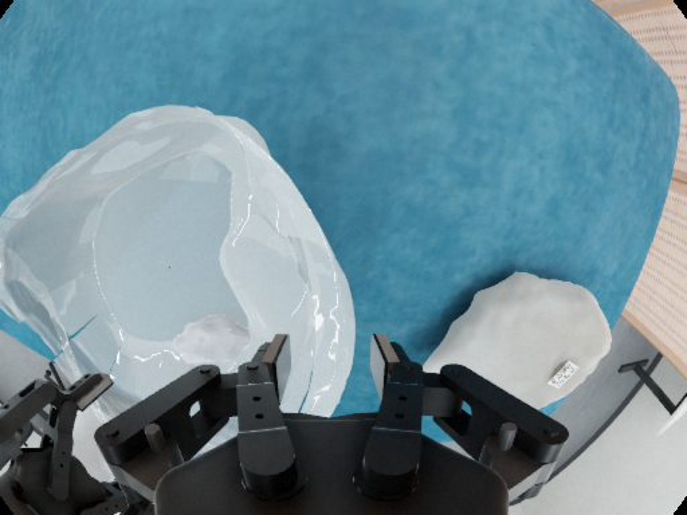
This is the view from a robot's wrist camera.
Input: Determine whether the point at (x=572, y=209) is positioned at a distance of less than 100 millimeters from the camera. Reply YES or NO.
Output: NO
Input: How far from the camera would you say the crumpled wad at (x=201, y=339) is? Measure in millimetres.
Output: Approx. 256 millimeters
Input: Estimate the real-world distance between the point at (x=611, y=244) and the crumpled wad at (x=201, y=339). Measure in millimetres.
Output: Approx. 512 millimeters
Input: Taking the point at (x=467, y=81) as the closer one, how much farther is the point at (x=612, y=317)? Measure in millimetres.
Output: Approx. 122 millimeters
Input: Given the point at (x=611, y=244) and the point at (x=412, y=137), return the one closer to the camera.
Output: The point at (x=412, y=137)
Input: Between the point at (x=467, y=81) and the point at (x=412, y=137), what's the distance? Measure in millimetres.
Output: Approx. 75 millimeters
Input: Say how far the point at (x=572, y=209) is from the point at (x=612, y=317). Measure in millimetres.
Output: Approx. 255 millimeters
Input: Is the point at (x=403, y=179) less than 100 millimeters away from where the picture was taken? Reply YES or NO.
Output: NO
